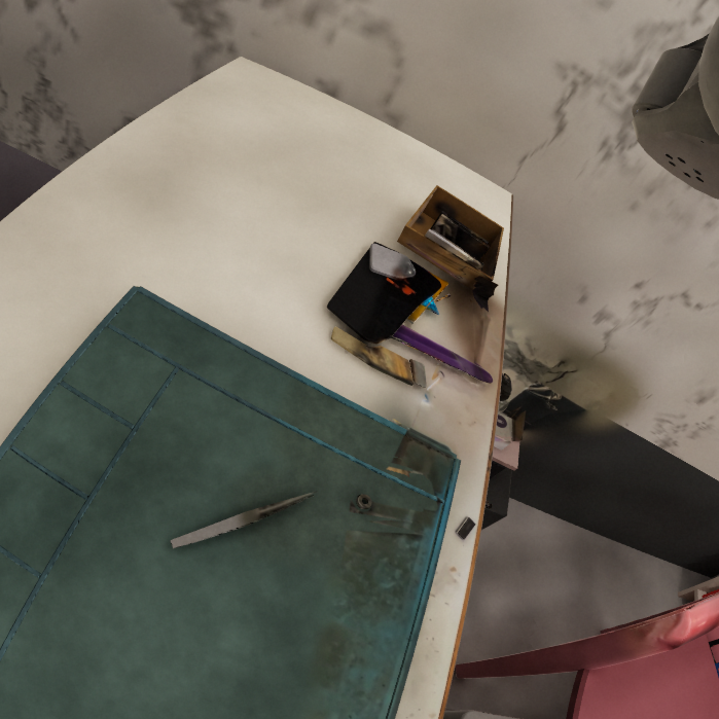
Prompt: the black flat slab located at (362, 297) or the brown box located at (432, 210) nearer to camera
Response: The black flat slab.

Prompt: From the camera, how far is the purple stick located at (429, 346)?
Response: 53.8 centimeters.

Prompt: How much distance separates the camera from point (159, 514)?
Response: 34.1 centimeters.

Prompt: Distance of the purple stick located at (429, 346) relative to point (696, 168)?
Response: 31.7 centimeters.

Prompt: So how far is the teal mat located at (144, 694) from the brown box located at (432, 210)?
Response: 64.0 centimeters.

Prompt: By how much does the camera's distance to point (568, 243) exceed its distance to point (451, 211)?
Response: 22.6 centimeters.

